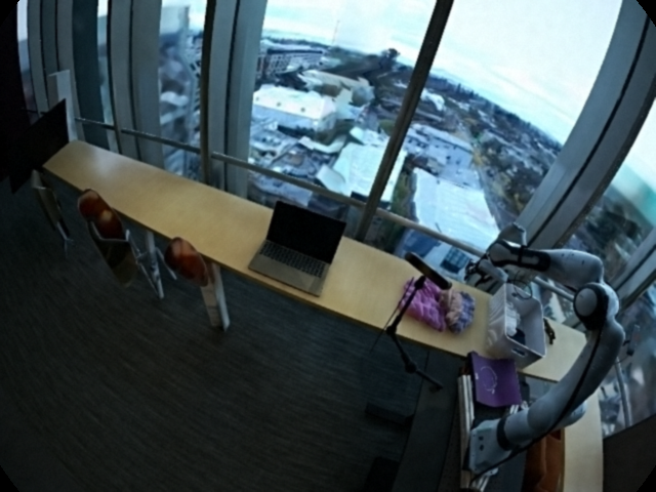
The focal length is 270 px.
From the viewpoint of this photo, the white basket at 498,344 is 3 ft away.
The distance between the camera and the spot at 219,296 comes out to 5 ft.
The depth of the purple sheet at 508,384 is 3 ft.
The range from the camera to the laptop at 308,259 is 4 ft.
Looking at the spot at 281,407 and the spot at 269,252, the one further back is the spot at 281,407.
